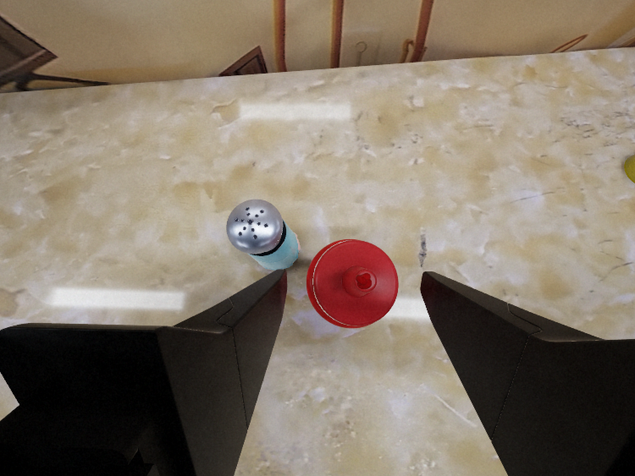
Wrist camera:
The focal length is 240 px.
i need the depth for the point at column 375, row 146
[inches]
It's roughly 10.6in from the lens.

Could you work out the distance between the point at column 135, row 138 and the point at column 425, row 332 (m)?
Around 0.375m, point to point.

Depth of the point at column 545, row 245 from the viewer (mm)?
About 237mm from the camera.

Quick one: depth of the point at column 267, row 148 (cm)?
Its depth is about 27.3cm.

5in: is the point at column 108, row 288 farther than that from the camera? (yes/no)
yes

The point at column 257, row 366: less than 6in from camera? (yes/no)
yes

